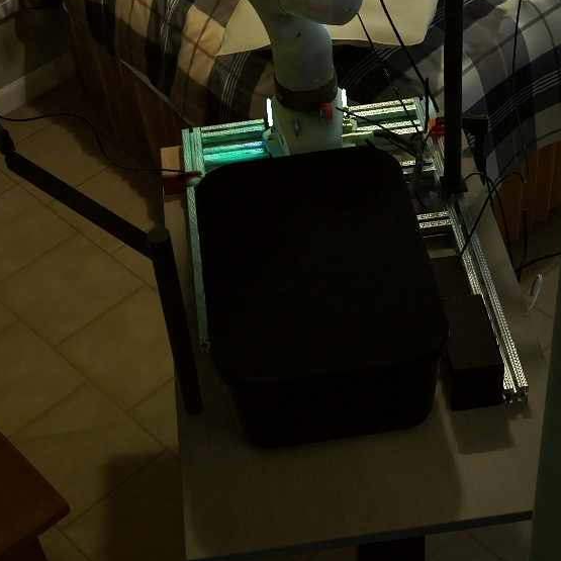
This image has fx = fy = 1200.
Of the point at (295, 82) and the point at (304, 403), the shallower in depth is the point at (304, 403).
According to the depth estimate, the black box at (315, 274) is 1.89 metres from the camera.
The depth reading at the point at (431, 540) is 2.59 metres.
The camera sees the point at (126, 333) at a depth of 3.10 metres.
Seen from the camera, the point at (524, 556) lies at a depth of 2.54 metres.
